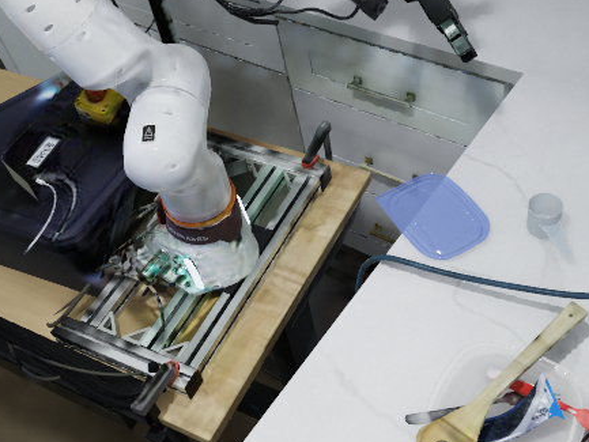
depth reading for the spot at pixel (x=216, y=299) (m): 1.3
the red spoon at (x=582, y=416)–the small black box at (x=49, y=148) distance (m): 0.9
farther item, the spot at pixel (x=82, y=361) vs the frosted measuring scoop at (x=539, y=225): spot at pixel (x=82, y=361)
the red spoon at (x=582, y=416) vs the blue plastic lid at (x=429, y=199) nearer: red spoon
the spot at pixel (x=61, y=332) ↔ the snack bar at (x=493, y=427) distance (m): 0.8
farther from viewpoint the small black box at (x=49, y=148) vs the spot at pixel (x=293, y=37): spot at pixel (x=293, y=37)
